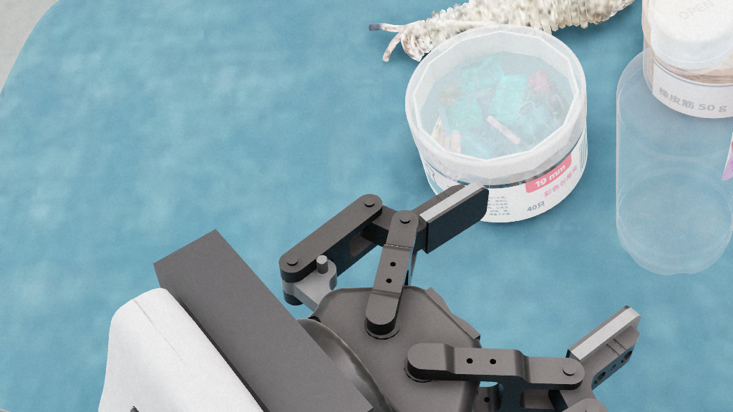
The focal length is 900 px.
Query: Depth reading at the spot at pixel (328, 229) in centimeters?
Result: 40.1 centimetres
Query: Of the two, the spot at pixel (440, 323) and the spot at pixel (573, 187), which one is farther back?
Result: the spot at pixel (573, 187)
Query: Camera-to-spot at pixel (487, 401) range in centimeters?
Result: 37.2 centimetres
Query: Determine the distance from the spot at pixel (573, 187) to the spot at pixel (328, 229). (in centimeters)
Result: 18.6 centimetres
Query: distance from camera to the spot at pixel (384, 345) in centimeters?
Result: 36.0 centimetres
